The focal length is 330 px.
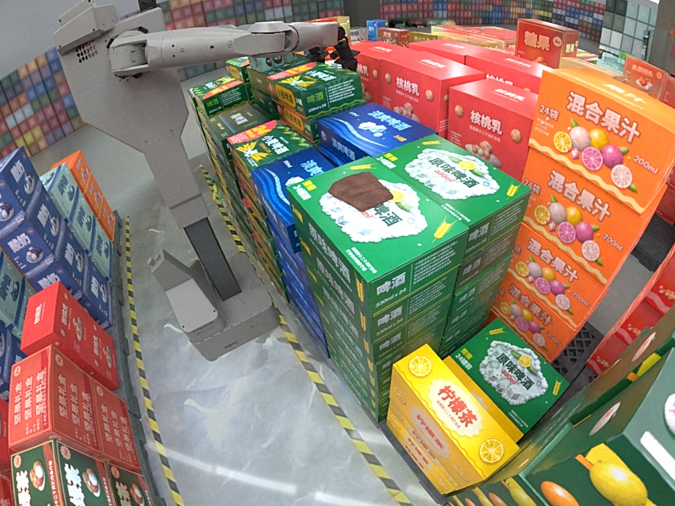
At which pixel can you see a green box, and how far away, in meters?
[366,251], 0.683 meters

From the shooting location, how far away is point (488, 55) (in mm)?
1117

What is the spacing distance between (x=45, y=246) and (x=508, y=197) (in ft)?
6.78

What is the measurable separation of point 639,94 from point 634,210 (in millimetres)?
362

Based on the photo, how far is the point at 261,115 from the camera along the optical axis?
163.5cm

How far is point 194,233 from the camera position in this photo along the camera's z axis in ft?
4.66

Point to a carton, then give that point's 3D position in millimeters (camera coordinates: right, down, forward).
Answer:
(21, 193), at (-1613, -277, 1141)

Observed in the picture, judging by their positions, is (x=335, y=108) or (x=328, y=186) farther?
(x=335, y=108)

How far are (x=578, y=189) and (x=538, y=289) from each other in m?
0.44

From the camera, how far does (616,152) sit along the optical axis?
0.59 metres

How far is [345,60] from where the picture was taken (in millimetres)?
1192

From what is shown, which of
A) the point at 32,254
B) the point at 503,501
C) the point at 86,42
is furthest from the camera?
the point at 32,254

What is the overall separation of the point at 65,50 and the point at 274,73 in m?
0.99

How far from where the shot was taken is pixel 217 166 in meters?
2.20

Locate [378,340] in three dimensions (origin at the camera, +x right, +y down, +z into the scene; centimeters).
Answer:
(10.0, 21.8, 80.7)

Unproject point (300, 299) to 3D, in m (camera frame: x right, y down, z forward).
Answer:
(-0.168, 0.211, 1.519)

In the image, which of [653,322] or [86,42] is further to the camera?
[653,322]

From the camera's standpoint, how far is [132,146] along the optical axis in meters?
1.03

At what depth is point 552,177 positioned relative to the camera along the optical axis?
0.82 meters
